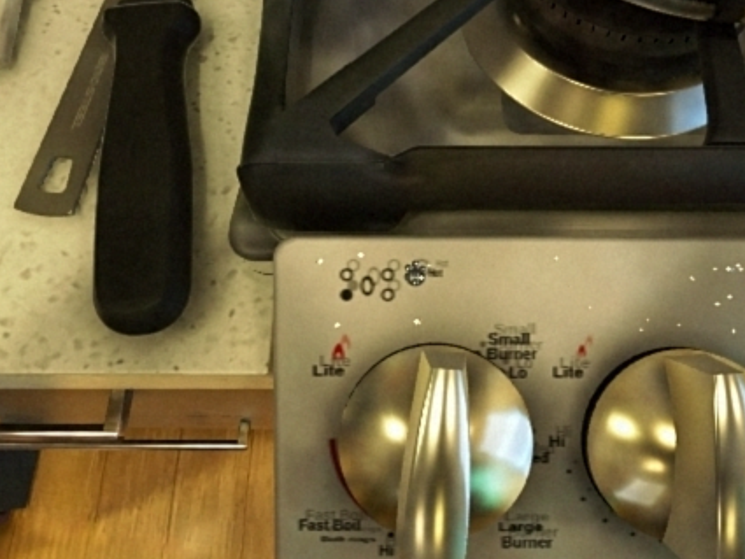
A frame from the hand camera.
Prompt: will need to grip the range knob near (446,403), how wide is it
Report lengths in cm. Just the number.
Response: 5.1

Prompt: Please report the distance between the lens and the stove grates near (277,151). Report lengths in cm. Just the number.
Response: 15.2

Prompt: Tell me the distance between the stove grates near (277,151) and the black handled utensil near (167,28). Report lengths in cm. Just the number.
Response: 9.1

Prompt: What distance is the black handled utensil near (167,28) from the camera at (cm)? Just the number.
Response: 20.0

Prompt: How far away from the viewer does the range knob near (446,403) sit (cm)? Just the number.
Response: 12.2

